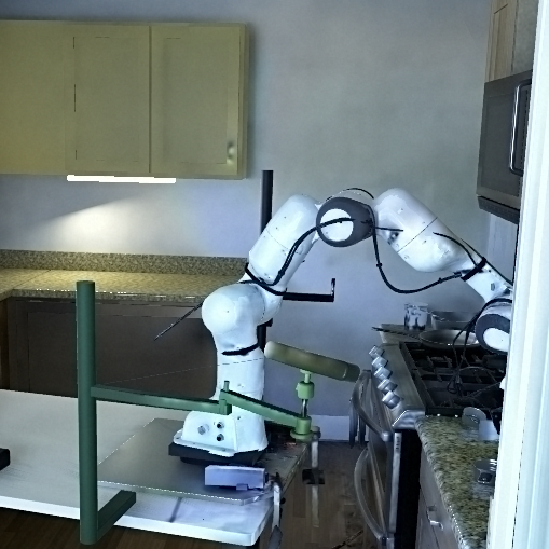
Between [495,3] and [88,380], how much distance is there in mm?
2225

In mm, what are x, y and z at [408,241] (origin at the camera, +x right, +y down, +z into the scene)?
(271, -67, 1708)

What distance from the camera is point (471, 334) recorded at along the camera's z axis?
2.824 metres

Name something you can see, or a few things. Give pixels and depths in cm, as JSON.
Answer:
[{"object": "silver pan", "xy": [434, 345], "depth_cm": 270.4}]

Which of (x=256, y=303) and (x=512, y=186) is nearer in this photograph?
(x=256, y=303)

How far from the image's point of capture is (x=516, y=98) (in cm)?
221.0

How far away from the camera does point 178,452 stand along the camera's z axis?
1914mm

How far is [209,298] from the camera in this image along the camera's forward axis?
1.821m

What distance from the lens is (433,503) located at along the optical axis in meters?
1.944

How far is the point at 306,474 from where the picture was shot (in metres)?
2.097

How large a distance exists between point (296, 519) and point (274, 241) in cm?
213.6

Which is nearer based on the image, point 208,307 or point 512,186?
point 208,307

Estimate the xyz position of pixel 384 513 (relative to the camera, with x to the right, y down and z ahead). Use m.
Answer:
(0.315, 0.686, 2.371)

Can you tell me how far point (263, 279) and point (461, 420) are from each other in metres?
0.695

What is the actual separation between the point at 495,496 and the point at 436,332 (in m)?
1.514

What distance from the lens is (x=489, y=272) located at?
179.2 cm

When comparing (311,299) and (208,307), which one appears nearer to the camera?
(208,307)

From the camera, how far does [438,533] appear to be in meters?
1.850
